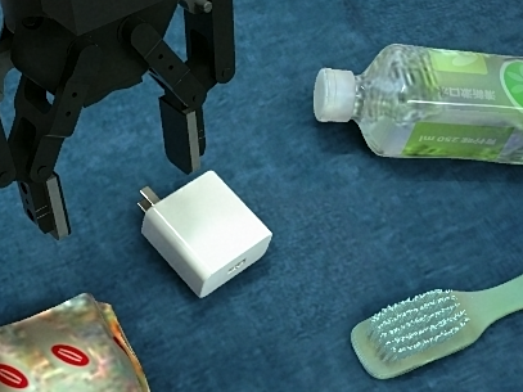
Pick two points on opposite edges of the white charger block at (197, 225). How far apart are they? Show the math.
True size ≈ 5.1 cm
Opposite edges: (163, 256), (233, 194)
Size in the image = √((233 − 163)² + (256 − 194)²) = 94 px
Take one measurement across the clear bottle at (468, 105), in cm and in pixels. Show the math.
True size ≈ 6.4 cm
Opposite edges: (463, 159), (474, 52)
Size in the image = √((474 − 463)² + (159 − 52)²) = 108 px
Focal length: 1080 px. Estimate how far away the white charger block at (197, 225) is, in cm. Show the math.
Depth = focal length × true size / size in the image = 1080 × 5.1 / 94 = 58.6 cm
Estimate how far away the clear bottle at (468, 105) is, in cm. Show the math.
Depth = focal length × true size / size in the image = 1080 × 6.4 / 108 = 64.0 cm
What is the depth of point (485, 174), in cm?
66.2
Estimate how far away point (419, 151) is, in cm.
64.2
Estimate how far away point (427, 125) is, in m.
0.623
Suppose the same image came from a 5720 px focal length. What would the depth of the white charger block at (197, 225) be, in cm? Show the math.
Depth = focal length × true size / size in the image = 5720 × 5.1 / 94 = 310.3 cm
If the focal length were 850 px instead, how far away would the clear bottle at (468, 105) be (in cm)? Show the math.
Depth = focal length × true size / size in the image = 850 × 6.4 / 108 = 50.4 cm
